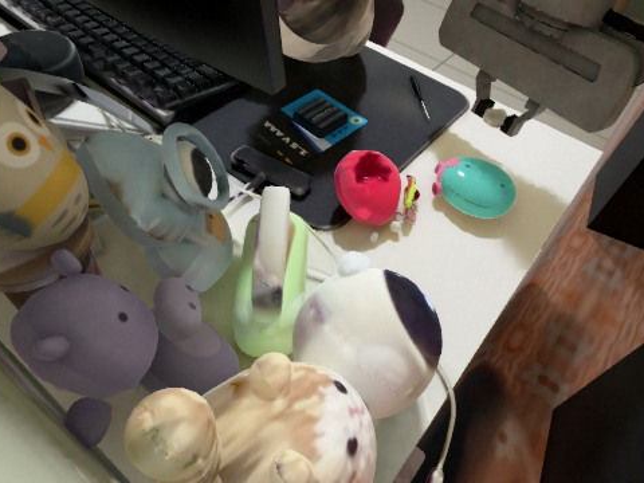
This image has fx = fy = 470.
Input: Guess how far the pink-red oval shell @ (364, 200) is from the lens. Roughly is fine.
Output: 43 cm
Input: whether the point at (277, 196) is farther from the viewer than the white rounded gadget @ (348, 315)
Output: Yes
Input: Is the point at (277, 154) nearer to the camera than the pale green rounded box @ (259, 275), or the other way round?
Output: The pale green rounded box @ (259, 275)
